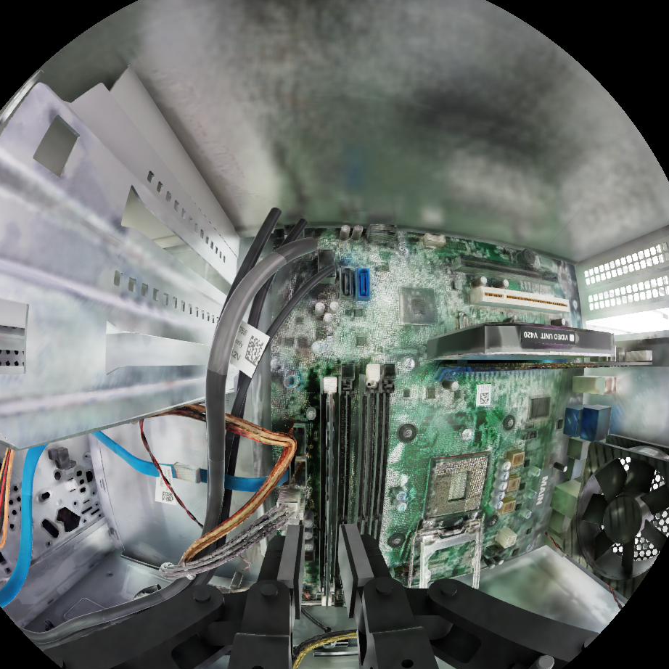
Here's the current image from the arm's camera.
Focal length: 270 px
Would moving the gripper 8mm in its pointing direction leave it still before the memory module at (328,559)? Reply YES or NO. YES
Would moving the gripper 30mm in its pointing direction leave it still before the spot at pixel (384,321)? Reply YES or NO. YES
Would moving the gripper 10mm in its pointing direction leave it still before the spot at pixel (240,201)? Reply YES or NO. YES
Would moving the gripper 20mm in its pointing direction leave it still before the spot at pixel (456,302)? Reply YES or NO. YES
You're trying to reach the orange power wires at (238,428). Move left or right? left
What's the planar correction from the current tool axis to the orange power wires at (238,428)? 34mm to the left; 51mm up
